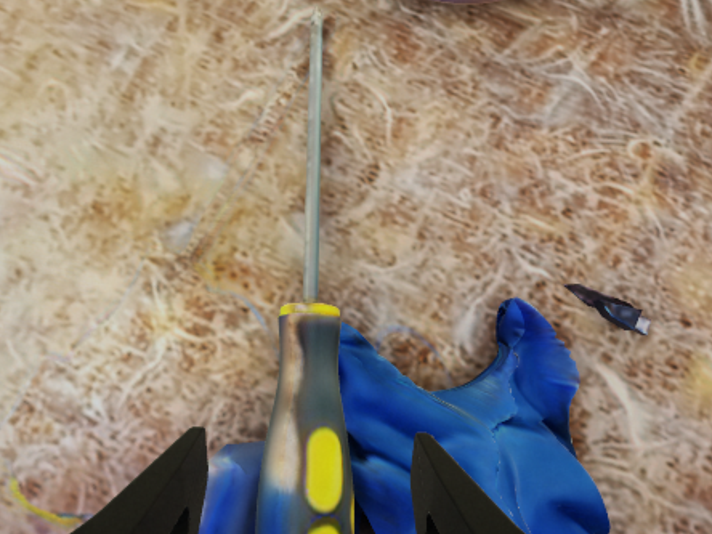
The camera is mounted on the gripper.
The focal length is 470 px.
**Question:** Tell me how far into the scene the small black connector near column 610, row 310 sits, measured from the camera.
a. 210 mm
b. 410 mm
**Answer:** a

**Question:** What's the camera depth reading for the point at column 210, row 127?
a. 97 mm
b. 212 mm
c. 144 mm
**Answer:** b

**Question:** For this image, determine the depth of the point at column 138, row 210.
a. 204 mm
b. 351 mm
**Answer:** a

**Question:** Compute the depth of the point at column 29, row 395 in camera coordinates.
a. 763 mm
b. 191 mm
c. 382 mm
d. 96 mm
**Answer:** b

